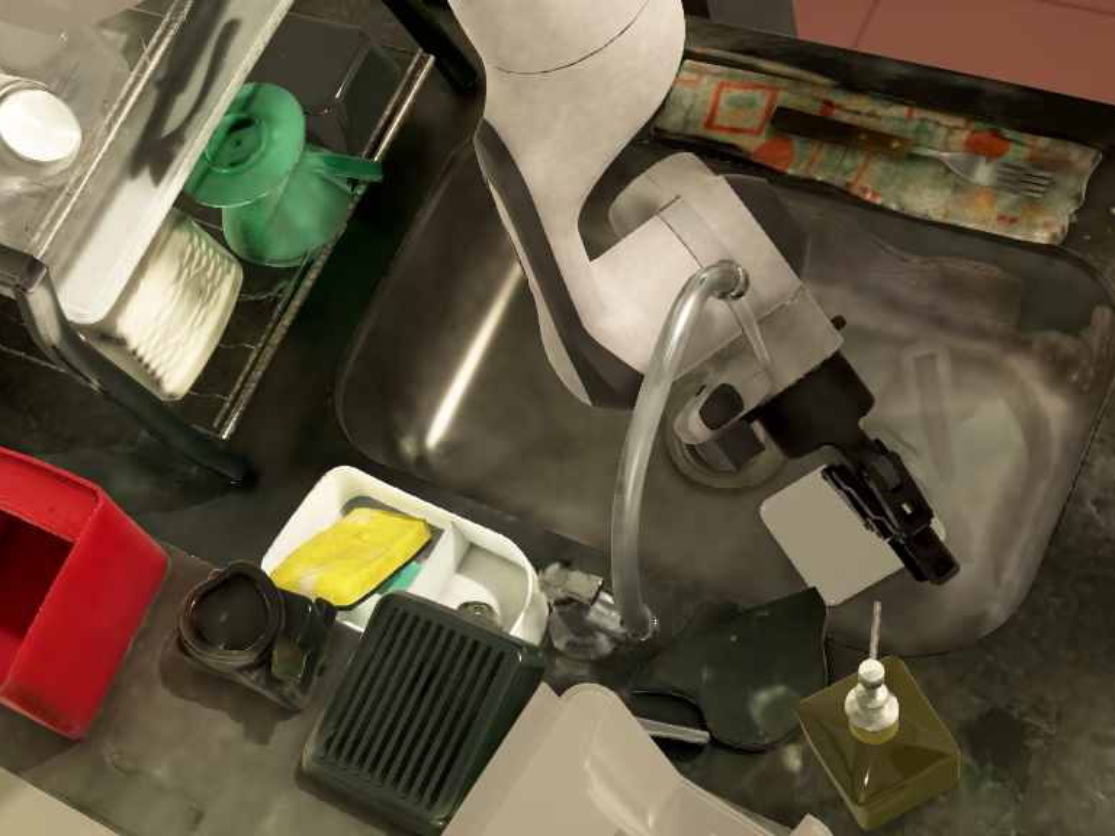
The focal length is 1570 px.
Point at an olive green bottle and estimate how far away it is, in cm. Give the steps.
Position in the image: (866, 787)
Opposite edges: (826, 771), (934, 712)
Size in pixels = √((934 − 826)² + (771 − 712)²) = 123 px
Actual size ≈ 7.0 cm
Depth = focal length × actual size / size in pixels = 1570 × 7.0 / 123 = 89.3 cm
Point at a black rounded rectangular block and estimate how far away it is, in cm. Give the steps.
Position in the image: (504, 695)
Opposite edges: (374, 812), (470, 616)
Size in pixels = √((470 − 374)² + (812 − 616)²) = 218 px
Actual size ≈ 10.4 cm
Depth = focal length × actual size / size in pixels = 1570 × 10.4 / 218 = 74.9 cm
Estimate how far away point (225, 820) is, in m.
0.79
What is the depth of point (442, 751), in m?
0.74
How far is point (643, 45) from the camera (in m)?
0.82
